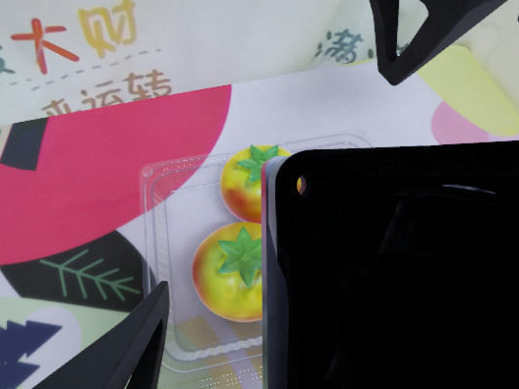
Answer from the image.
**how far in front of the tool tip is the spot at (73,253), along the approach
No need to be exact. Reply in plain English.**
Close to 0.12 meters.

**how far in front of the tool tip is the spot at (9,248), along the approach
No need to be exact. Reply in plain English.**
Close to 0.13 meters.

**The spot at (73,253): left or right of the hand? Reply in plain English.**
For the spot at (73,253), it's left.

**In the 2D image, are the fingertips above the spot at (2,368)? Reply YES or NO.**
YES.

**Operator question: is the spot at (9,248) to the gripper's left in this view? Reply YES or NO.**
YES

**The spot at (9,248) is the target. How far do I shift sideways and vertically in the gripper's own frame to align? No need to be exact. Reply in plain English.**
Aligning the claw with the spot at (9,248) in the gripper's frame takes 0.21 meters to the left and 0.07 meters down.

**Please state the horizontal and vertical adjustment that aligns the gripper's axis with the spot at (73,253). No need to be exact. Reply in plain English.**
Move 0.15 meters to the left and 0.08 meters down.

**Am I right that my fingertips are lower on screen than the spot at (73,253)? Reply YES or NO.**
YES.

